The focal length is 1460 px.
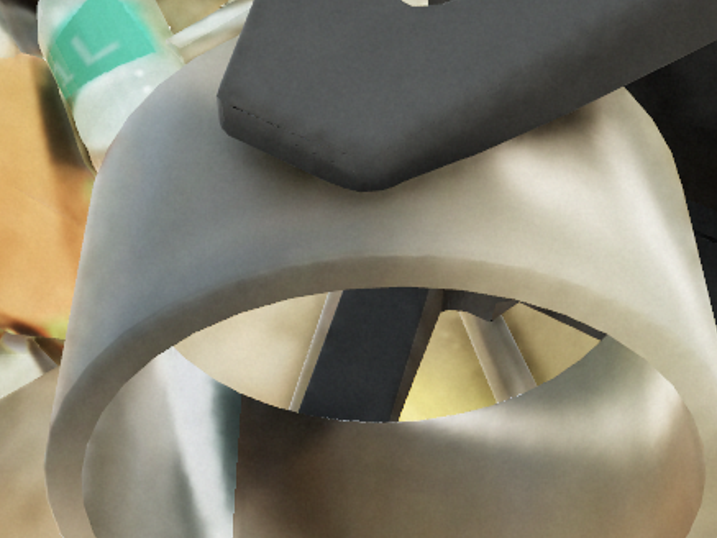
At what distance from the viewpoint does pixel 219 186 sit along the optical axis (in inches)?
4.20

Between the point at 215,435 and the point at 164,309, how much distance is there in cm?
4.6

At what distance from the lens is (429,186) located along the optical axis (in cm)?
10.2

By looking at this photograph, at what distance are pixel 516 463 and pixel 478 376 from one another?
1.753 ft

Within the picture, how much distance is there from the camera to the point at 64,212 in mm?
863

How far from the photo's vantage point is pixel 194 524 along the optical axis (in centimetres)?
13.5

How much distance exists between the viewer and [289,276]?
98mm

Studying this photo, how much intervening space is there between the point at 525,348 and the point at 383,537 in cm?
54.6

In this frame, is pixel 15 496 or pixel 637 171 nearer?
pixel 637 171

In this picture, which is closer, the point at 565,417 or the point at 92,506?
the point at 92,506

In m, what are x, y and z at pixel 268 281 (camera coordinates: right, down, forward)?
(-0.006, 0.001, 0.098)

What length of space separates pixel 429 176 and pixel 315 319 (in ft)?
2.049

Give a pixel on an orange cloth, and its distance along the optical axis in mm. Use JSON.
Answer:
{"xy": [15, 199], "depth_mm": 855}

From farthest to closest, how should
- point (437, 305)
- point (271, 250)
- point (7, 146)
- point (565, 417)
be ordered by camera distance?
point (7, 146)
point (437, 305)
point (565, 417)
point (271, 250)

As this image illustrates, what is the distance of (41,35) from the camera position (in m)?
0.919

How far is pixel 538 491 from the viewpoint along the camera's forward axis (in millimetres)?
142

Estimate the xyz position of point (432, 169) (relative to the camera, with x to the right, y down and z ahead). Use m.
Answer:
(0.005, -0.007, 0.103)

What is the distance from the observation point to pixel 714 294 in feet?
0.582

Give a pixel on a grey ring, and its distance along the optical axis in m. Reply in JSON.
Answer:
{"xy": [169, 519], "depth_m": 0.133}
